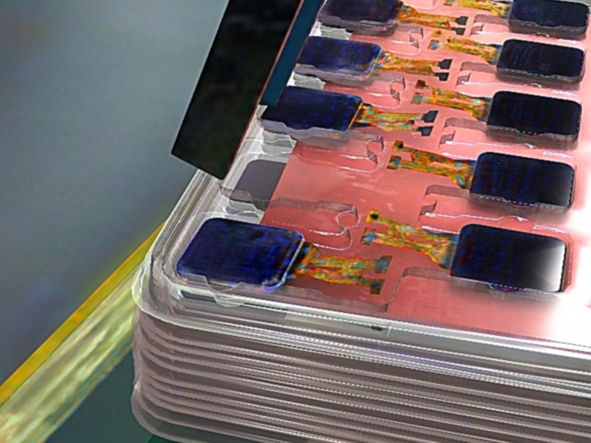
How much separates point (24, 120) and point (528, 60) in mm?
1652

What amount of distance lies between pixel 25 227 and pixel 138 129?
331 mm

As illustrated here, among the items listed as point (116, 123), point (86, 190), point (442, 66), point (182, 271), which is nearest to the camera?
point (182, 271)

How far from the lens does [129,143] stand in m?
1.996

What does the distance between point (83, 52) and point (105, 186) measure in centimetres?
48.8

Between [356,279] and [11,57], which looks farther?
[11,57]

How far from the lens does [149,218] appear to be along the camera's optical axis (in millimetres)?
1815

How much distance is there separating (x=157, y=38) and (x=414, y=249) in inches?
78.56

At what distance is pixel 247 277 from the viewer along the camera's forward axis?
0.386 m

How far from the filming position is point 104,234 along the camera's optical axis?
5.836ft

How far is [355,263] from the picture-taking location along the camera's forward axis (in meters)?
0.388

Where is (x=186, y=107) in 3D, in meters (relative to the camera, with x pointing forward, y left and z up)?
(2.102, 0.201, 0.210)

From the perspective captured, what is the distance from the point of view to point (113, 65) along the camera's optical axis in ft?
7.326

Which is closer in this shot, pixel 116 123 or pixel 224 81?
pixel 224 81

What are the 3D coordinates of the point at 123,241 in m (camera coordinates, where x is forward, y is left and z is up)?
(1.763, 0.264, -0.031)

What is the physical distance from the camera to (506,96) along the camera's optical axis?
490 mm

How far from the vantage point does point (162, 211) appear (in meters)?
1.830

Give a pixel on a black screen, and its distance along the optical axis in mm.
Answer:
(517, 183), 435 mm
